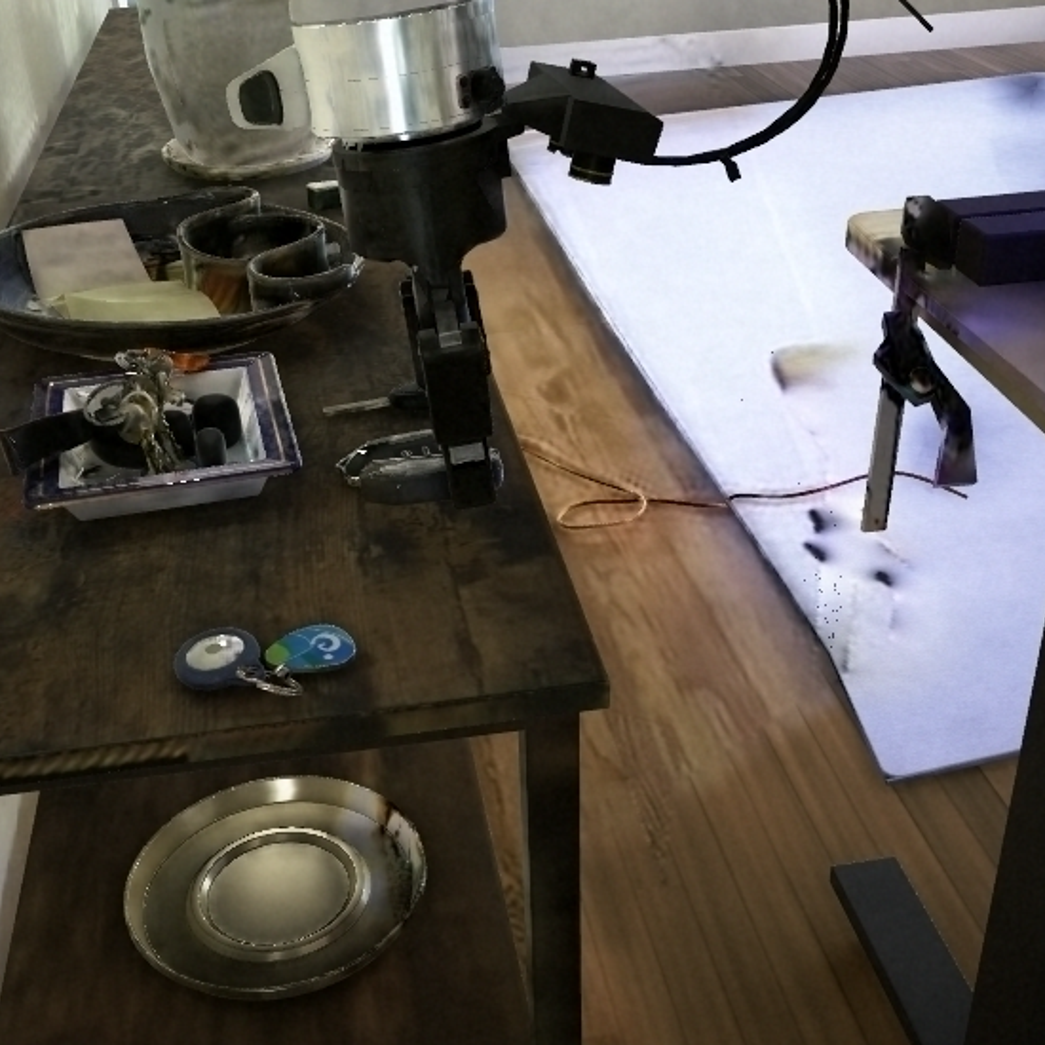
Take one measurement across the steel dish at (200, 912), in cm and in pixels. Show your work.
Physical size ≈ 20.3 cm
Opposite edges: (127, 925), (423, 851)
Size in pixels = √((423 − 127)² + (925 − 851)²) = 305 px
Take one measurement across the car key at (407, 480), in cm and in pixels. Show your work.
Physical size ≈ 4.4 cm
Opposite edges: (359, 485), (448, 477)
Size in pixels = √((448 − 359)² + (485 − 477)²) = 89 px
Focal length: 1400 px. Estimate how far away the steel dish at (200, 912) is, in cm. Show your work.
Distance = focal length × physical size / size in pixels = 1400 × 20.3 / 305 = 93.2 cm
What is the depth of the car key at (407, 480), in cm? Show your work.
Distance = focal length × physical size / size in pixels = 1400 × 4.4 / 89 = 69.2 cm
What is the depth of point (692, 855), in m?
1.572
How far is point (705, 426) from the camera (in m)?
2.479
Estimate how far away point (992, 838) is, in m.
1.575
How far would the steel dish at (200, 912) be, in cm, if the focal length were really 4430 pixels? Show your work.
Distance = focal length × physical size / size in pixels = 4430 × 20.3 / 305 = 294.8 cm
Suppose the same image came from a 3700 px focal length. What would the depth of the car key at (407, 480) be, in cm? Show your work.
Distance = focal length × physical size / size in pixels = 3700 × 4.4 / 89 = 182.9 cm
